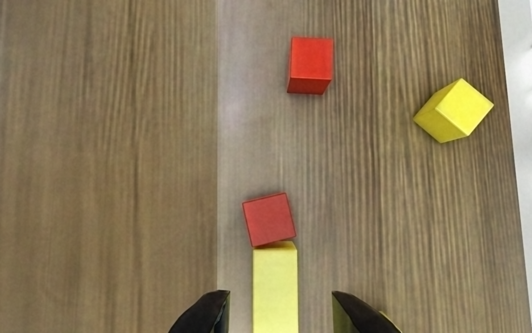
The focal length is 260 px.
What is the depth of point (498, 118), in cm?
19.9
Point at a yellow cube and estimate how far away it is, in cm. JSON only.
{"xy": [461, 107], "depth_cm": 17.1}
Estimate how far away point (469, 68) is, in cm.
20.2
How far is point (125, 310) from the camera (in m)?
0.185
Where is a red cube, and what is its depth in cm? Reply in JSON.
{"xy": [279, 226], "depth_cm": 16.3}
